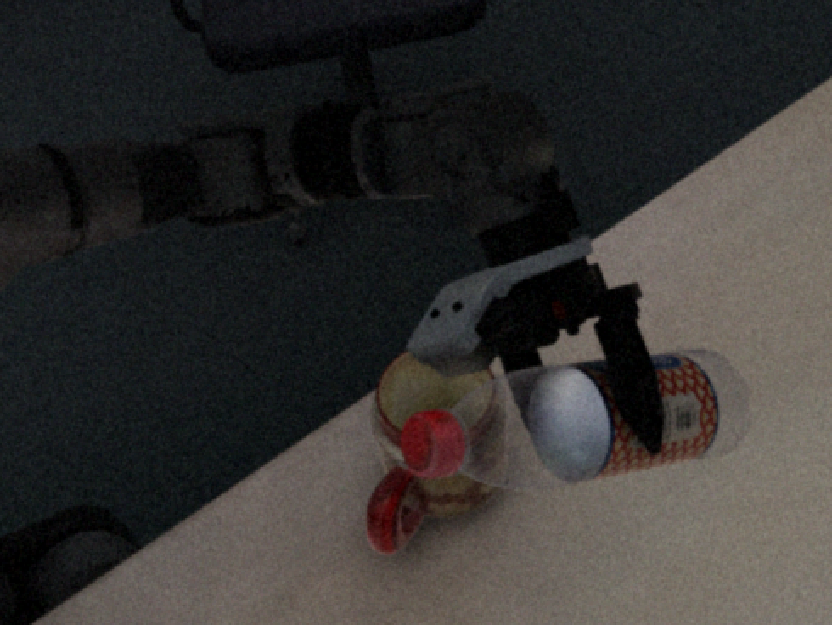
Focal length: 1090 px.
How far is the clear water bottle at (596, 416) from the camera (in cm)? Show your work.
Actual span ≈ 6.2 cm
Opposite edges: (588, 361), (606, 478)
Span in the image = √((606 - 588)² + (478 - 361)²) = 118 px
Depth = focal length · actual span / span in the image = 1090 · 6.2 / 118 = 57.3 cm
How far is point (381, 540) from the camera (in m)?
0.689
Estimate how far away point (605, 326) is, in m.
0.569
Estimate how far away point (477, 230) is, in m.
0.597
